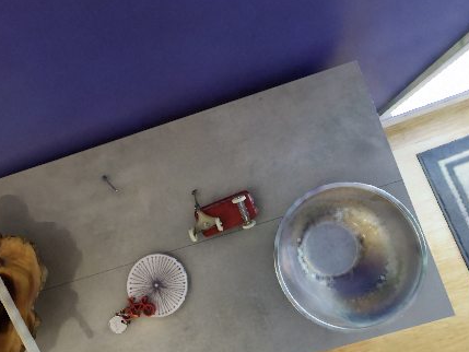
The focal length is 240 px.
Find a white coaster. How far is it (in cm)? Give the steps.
Location: (172, 290)
Opposite edges: (137, 262), (180, 305)
Size in pixels = sqrt((180 - 137)^2 + (305 - 262)^2) = 61 px
Real size ≈ 10.3 cm
Distance = focal length * real size / size in pixels = 240 * 10.3 / 61 = 40.5 cm
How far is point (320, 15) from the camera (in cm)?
32.7
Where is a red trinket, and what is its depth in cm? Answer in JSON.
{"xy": [128, 313], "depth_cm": 38.9}
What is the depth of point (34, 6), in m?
0.21
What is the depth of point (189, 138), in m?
0.42
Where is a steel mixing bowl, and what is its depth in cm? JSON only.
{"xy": [364, 251], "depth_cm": 37.9}
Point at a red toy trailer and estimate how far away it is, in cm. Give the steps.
Location: (220, 211)
Opposite edges: (194, 215), (256, 216)
Size in pixels = sqrt((256 - 194)^2 + (216 - 215)^2) = 62 px
Real size ≈ 9.9 cm
Distance = focal length * real size / size in pixels = 240 * 9.9 / 62 = 38.3 cm
